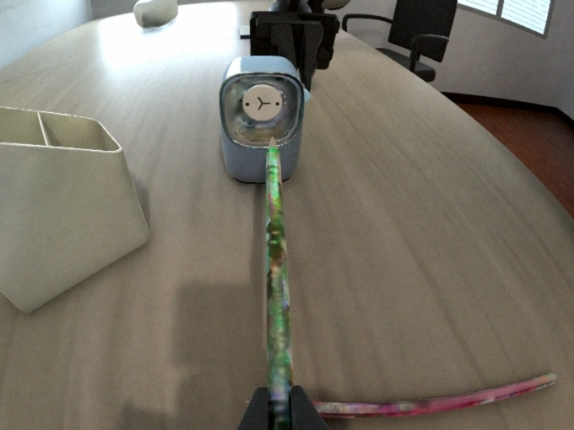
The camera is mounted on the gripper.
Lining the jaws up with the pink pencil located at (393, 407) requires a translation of 56 mm to the right and 44 mm down.
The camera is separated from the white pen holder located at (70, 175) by 130 mm.
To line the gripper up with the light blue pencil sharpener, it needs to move 13 mm to the left.
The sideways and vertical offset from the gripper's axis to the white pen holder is 102 mm to the left and 57 mm up.
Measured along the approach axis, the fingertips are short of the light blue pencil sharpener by 140 mm.
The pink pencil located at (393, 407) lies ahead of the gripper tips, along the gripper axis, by 21 mm.
